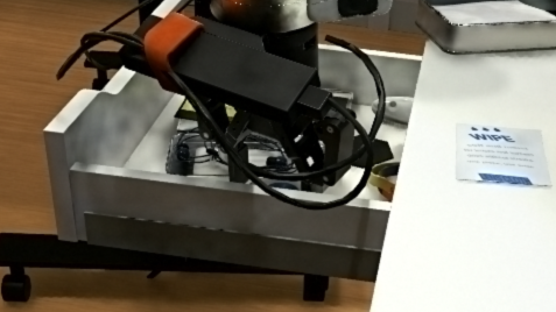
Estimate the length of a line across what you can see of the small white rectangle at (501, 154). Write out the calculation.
True span ≈ 5.9 cm
Opposite edges: (455, 151), (545, 157)
Apparent span = √((545 − 455)² + (157 − 151)²) = 90 px
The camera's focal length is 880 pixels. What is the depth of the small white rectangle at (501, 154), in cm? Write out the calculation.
Depth = focal length × true span ÷ apparent span = 880 × 5.9 ÷ 90 = 57.7 cm
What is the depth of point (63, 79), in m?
2.36
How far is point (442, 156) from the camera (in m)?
0.57
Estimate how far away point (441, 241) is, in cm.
49.0
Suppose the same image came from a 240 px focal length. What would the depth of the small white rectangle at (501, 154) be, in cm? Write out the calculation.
Depth = focal length × true span ÷ apparent span = 240 × 5.9 ÷ 90 = 15.7 cm
